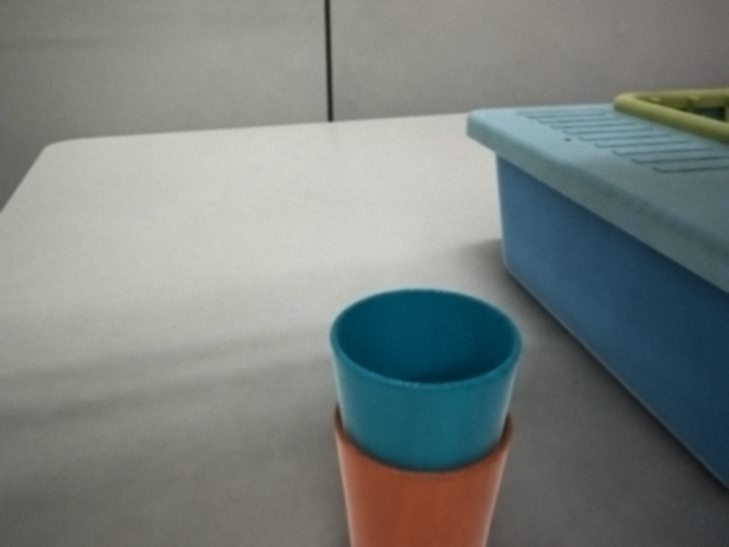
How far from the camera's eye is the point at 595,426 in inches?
8.85

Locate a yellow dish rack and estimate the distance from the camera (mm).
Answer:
[663,116], 295 mm

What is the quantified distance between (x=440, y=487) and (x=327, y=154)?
508mm

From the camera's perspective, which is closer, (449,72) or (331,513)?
(331,513)

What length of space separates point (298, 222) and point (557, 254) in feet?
0.671

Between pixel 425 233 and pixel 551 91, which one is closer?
pixel 425 233

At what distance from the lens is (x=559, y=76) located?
830 mm

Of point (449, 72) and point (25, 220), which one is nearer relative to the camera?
point (25, 220)

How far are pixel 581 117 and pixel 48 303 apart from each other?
0.295 meters

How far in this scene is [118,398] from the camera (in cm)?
24.2

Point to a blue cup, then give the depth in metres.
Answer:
(457,362), 0.153 metres

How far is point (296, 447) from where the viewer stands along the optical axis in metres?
0.215

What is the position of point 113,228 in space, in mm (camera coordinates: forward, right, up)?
(417, -172, 31)

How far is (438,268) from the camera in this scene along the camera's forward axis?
0.354 metres

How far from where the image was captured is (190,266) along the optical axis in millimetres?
359

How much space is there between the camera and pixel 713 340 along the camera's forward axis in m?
0.180

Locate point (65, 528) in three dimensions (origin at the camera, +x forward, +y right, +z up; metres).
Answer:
(0.183, -0.090, -0.077)

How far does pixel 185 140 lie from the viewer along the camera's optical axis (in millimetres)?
666

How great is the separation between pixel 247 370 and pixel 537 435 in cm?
12.0
